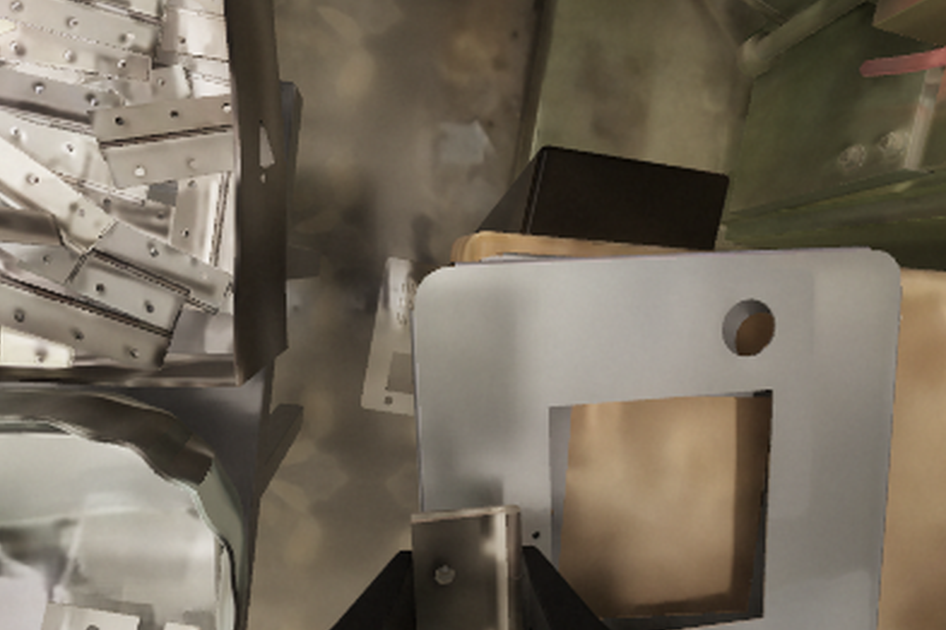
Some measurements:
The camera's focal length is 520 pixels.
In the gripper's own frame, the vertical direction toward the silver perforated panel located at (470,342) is up.
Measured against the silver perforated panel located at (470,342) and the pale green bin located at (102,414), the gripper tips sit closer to the silver perforated panel.
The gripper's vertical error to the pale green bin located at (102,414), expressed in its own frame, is 0.5 inches down.
